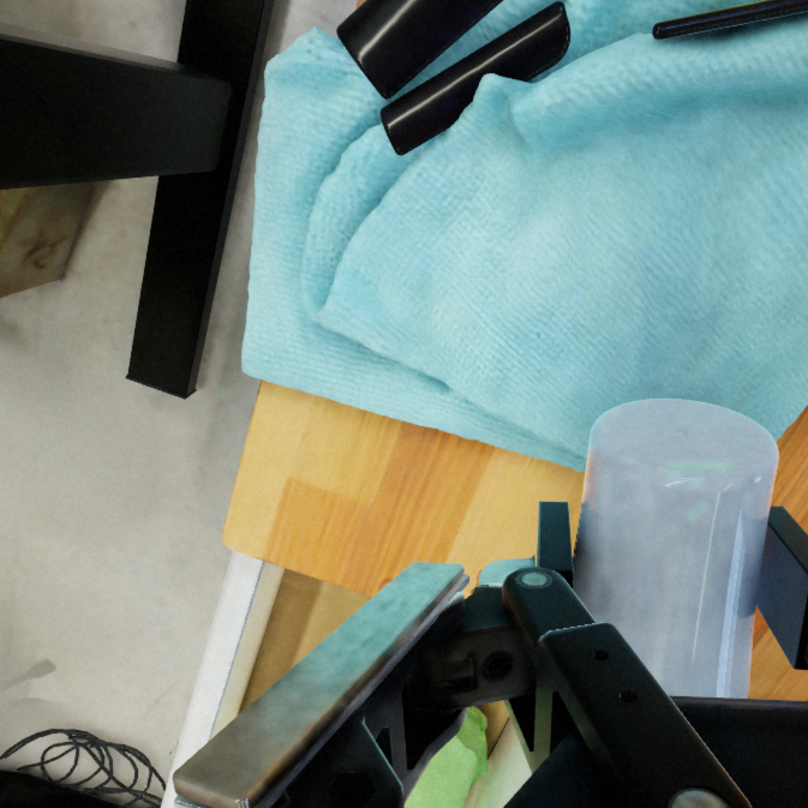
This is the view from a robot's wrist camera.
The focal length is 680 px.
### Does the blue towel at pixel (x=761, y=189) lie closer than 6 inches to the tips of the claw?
yes

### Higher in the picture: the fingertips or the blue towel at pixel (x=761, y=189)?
the blue towel at pixel (x=761, y=189)

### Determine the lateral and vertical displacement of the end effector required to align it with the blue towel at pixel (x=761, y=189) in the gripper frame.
right by 1.1 inches, then up by 3.2 inches

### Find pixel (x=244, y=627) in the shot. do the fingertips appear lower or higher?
higher

